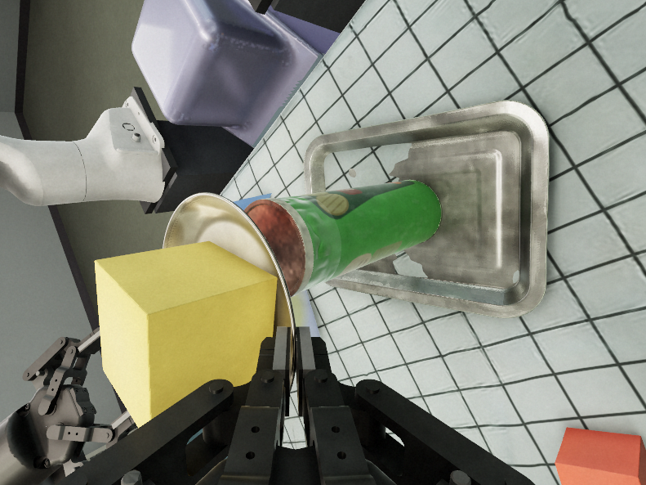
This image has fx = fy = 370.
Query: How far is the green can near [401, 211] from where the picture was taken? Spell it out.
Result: Three hundred twelve millimetres
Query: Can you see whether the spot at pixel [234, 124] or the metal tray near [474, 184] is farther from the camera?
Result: The spot at pixel [234, 124]
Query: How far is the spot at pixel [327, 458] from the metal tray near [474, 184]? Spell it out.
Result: Three hundred six millimetres
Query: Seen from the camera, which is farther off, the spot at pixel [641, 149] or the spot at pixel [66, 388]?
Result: The spot at pixel [66, 388]
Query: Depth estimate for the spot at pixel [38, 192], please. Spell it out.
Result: Five hundred fifty-nine millimetres
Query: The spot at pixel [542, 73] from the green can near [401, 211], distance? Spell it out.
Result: One hundred fifty-one millimetres
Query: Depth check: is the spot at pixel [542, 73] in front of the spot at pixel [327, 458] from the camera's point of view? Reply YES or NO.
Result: NO
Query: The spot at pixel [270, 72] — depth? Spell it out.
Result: Six hundred forty-eight millimetres
